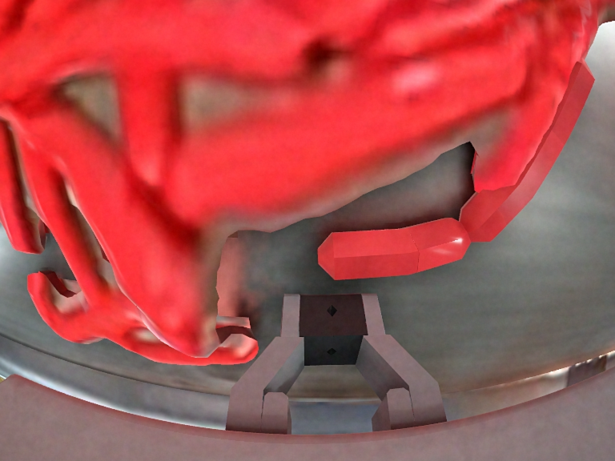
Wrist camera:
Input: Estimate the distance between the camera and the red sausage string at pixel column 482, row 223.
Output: 7.7cm
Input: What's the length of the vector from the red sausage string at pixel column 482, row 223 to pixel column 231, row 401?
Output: 8.1cm
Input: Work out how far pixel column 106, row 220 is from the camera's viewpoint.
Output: 6.9cm
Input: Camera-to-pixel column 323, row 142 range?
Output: 6.7cm
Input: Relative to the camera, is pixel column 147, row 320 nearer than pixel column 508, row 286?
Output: Yes
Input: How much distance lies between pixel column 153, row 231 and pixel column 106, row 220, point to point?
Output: 1.4cm
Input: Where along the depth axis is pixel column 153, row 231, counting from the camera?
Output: 7.4cm
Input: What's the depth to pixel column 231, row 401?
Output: 6.2cm
